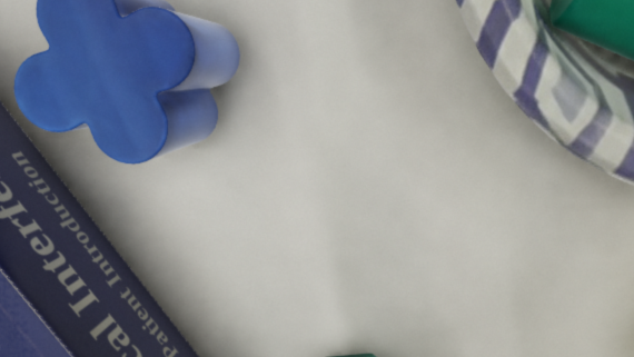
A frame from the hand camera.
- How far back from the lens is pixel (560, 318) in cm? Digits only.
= 17.1
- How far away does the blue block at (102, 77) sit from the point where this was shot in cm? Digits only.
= 13.4
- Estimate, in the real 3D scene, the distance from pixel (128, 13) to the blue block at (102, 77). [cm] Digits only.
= 1.6
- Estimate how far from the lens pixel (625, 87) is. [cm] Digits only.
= 14.3
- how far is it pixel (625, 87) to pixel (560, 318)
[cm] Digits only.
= 7.4
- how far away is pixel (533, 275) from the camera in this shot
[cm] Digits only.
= 17.0
